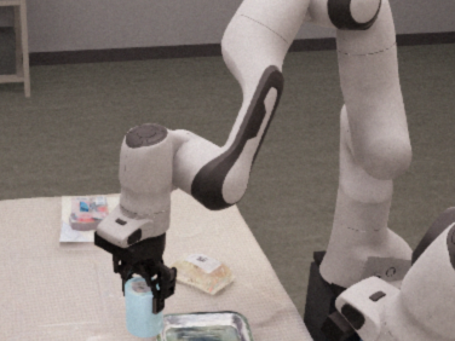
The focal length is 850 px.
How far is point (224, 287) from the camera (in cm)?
179.4
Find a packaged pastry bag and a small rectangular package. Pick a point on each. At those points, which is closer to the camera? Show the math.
Packaged pastry bag: at (201, 267), depth ≈ 179.2 cm
Small rectangular package: at (99, 204), depth ≈ 199.9 cm
Depths: 179.2 < 199.9
Closer: packaged pastry bag
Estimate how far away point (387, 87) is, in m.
1.598
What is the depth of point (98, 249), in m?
1.915
